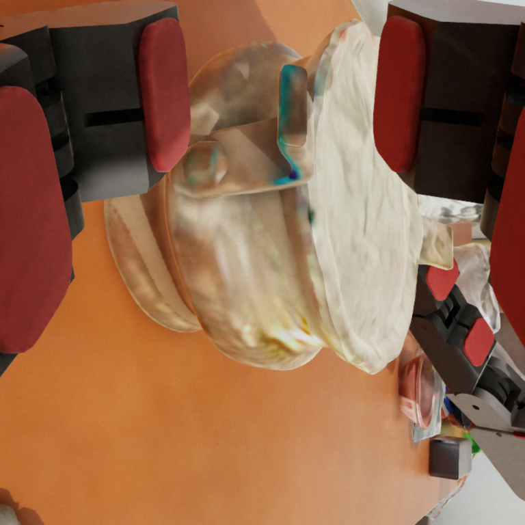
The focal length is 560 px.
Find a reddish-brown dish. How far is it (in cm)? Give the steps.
Location: (417, 373)
Edges: (414, 422), (418, 355)
Size in pixels = √((418 - 414)² + (422 - 355)²) = 67 px
Real size ≈ 8.2 cm
Distance = focal length · real size / size in pixels = 560 · 8.2 / 67 = 68.5 cm
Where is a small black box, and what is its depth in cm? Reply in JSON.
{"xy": [455, 463], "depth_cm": 83.4}
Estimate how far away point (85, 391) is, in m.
0.249
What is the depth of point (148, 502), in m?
0.285
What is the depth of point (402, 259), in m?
0.291
